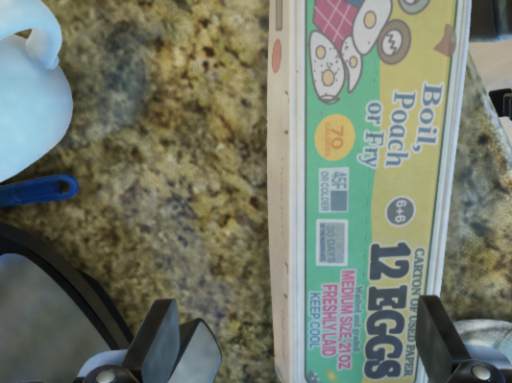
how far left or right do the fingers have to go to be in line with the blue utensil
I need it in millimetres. left 170
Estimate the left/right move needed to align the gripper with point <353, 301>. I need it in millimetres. right 31
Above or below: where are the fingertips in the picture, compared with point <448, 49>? below
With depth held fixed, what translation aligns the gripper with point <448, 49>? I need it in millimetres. right 72 / up 90
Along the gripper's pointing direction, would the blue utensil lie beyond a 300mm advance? no
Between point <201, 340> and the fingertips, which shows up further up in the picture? the fingertips
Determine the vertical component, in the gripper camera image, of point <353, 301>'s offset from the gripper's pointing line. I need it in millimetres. down 50
